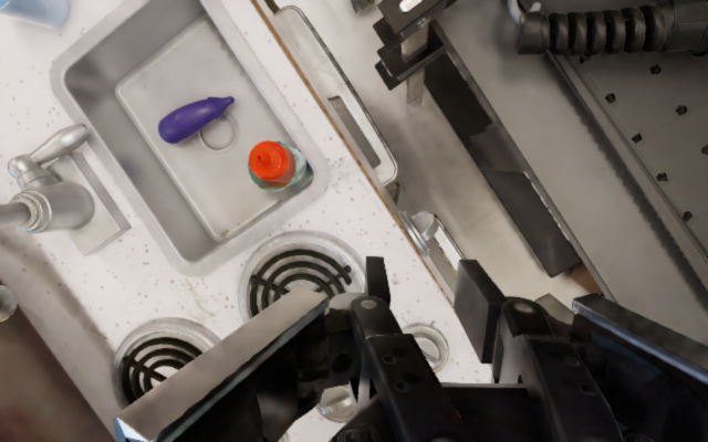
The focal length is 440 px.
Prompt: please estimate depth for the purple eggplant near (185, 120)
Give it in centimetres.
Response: approximately 46.2 cm

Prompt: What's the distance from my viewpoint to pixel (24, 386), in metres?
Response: approximately 0.431 m

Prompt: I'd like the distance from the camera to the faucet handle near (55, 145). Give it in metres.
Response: approximately 0.400 m

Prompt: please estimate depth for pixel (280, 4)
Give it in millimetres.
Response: approximately 940 mm

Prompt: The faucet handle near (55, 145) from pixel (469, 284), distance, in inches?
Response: approximately 16.0 in

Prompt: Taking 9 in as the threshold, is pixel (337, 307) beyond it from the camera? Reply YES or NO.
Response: NO

